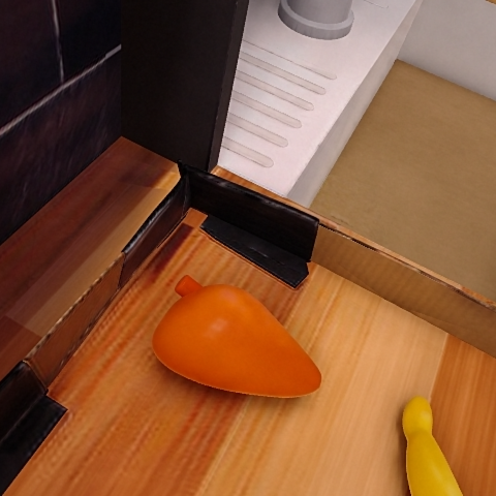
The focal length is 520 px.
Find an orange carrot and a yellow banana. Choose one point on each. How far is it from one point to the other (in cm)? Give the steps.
Orange carrot: pixel (208, 345), depth ≈ 15.5 cm
Yellow banana: pixel (427, 478), depth ≈ 15.6 cm
Difference in the image plane ≈ 7.7 cm
Depth difference = 15.6 − 15.5 = 0.1 cm
Distance = √(difference in the image plane² + depth difference²) = √(7.7² + 0.1²) = 7.7 cm
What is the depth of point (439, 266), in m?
0.369
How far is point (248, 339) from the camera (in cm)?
15.7
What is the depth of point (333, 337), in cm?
19.9
